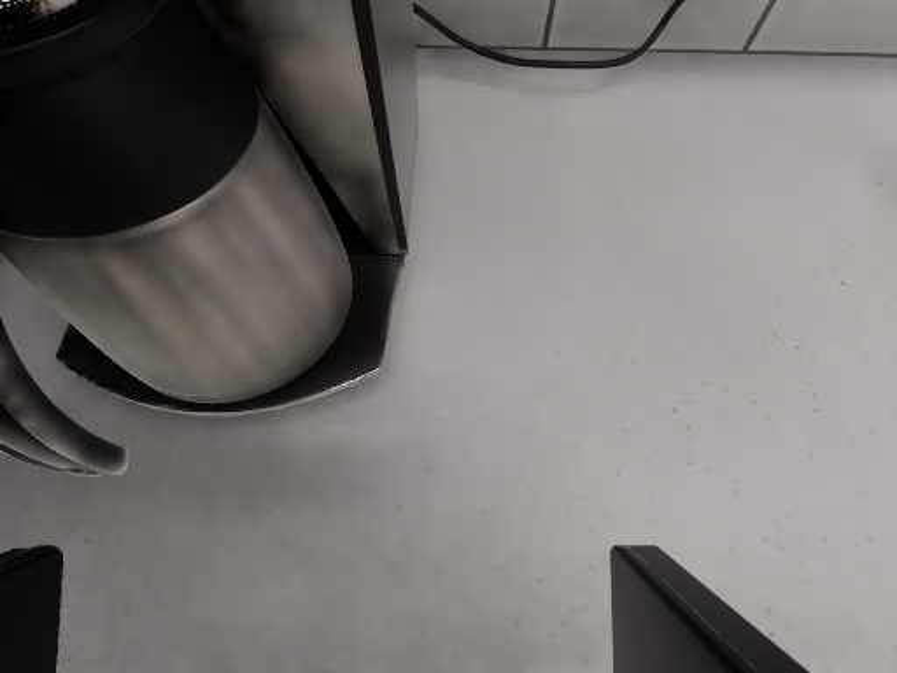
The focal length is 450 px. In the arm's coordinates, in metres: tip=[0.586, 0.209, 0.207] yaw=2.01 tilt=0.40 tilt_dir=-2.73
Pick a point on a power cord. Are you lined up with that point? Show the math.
Power cord: at (545, 65)
Going straight down, the gripper lands at: (413, 570)
Gap right in the picture ≈ 0.103 m
Gap up in the picture ≈ 0.389 m
Picture right, in the arm's axes = (cos(yaw), sin(yaw)) = (cos(2.01), sin(2.01)) = (-0.425, 0.905)
Picture up, in the arm's axes = (-sin(yaw), cos(yaw)) = (-0.905, -0.425)
Move = gap right × picture right + gap up × picture up = 0.103 × (-0.425, 0.905) + 0.389 × (-0.905, -0.425) = (-0.396, -0.072) m
Target = tip + move = (0.586, 0.209) + (-0.396, -0.072) = (0.190, 0.137) m
Length of the move = √((-0.396)² + (-0.072)²) = 0.402 m
Lined up (within 0.02 m)? 0.402 ≥ 0.02, so no
